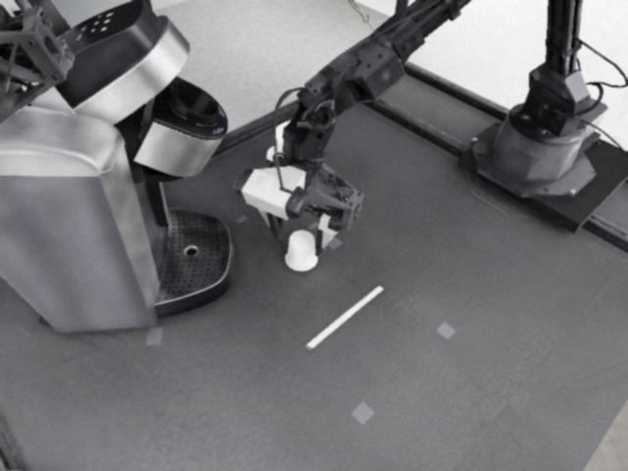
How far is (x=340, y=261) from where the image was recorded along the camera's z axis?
74.5 centimetres

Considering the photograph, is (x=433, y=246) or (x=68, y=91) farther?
(x=433, y=246)

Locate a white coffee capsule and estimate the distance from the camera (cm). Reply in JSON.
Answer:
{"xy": [302, 240], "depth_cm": 71.0}

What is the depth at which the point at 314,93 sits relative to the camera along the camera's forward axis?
0.56 meters

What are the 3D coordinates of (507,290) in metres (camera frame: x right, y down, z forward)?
(0.288, 0.082, 0.718)

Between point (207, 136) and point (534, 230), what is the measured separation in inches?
22.43

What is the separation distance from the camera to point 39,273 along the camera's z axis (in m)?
0.54

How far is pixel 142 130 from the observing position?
20.03 inches

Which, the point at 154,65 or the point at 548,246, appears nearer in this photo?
the point at 154,65

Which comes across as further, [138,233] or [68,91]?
[138,233]

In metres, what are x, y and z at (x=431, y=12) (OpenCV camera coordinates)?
(0.132, -0.252, 0.545)

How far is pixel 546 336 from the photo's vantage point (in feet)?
2.19

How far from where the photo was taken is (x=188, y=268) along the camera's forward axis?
2.241 ft

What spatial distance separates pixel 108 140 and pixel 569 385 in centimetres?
61.5

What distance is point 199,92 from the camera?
0.55m

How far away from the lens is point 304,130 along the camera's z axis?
1.953 feet

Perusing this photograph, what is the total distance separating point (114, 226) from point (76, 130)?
0.335ft

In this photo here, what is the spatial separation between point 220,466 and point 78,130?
0.38 meters
